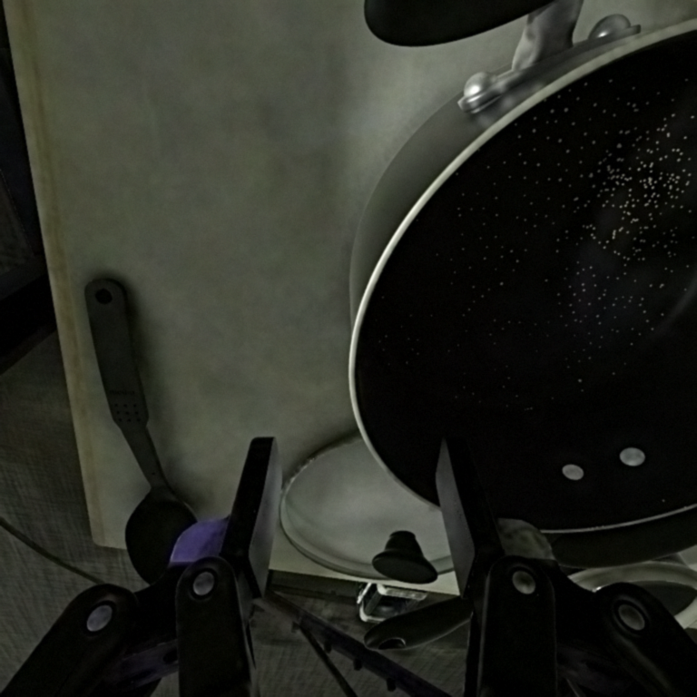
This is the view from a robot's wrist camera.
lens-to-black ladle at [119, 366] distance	27 cm
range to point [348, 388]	30 cm
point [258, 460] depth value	11 cm
